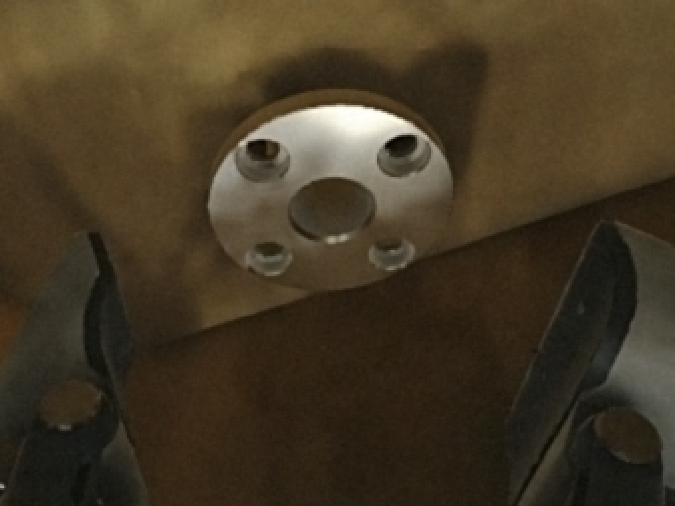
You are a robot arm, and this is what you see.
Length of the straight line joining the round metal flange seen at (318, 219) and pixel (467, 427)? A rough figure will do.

6 centimetres

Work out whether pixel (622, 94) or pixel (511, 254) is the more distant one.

pixel (511, 254)

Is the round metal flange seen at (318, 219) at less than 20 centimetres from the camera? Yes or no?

yes

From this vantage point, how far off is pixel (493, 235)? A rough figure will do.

19 centimetres

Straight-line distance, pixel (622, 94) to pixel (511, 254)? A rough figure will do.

5 centimetres

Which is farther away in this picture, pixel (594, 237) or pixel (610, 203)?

pixel (610, 203)

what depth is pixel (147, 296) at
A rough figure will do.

20 centimetres

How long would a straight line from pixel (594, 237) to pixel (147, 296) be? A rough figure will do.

14 centimetres

